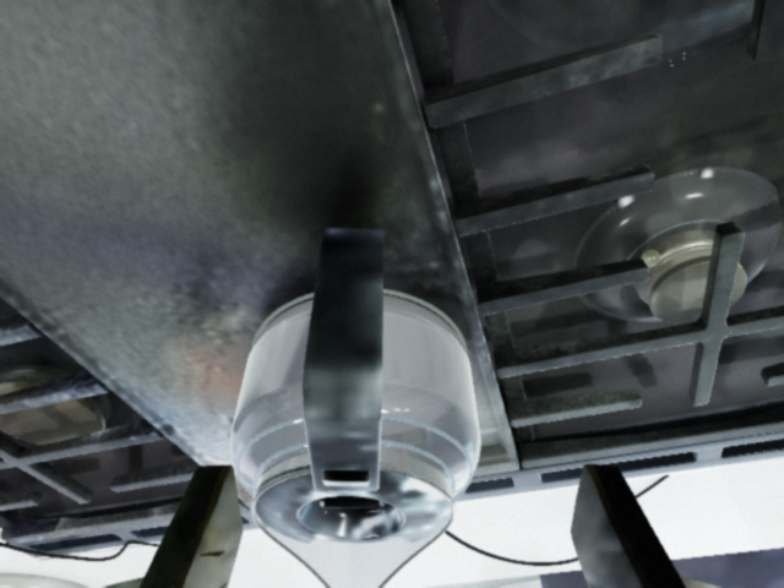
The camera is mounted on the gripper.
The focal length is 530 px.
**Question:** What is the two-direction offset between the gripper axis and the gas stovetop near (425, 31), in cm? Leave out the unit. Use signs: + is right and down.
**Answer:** [0.9, -9.5]

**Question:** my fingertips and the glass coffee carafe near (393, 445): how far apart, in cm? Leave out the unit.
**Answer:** 10.5

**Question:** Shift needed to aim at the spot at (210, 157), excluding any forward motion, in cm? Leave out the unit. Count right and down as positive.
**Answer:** [-7.9, -4.8]

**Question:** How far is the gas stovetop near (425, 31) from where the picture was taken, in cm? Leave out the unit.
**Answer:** 20.0

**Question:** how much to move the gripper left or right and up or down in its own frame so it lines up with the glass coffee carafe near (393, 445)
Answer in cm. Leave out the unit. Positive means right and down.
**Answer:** [-0.3, 6.4]

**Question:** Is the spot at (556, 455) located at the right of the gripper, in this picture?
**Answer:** Yes

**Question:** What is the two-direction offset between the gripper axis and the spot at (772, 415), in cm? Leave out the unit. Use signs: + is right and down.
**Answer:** [26.4, 14.5]

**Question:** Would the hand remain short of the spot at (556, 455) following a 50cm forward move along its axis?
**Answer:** No

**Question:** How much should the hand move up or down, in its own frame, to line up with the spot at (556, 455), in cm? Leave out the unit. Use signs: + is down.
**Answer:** 18.8

